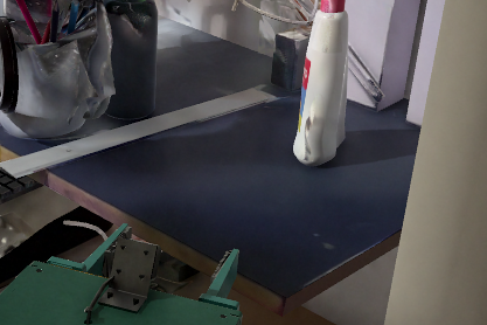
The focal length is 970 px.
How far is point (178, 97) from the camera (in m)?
1.105
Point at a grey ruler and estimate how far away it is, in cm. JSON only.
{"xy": [136, 132], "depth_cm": 101.4}
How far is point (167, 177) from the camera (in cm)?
94.3
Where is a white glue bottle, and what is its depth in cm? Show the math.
Pixel: (328, 133)
Edge pixels: (316, 165), (336, 12)
Apparent span = sqrt((336 - 316)^2 + (165 - 12)^2) = 154 px
True span ≈ 15.1 cm
Distance = focal length * true span / apparent span = 970 * 15.1 / 154 = 95.1 cm
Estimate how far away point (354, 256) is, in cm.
84.4
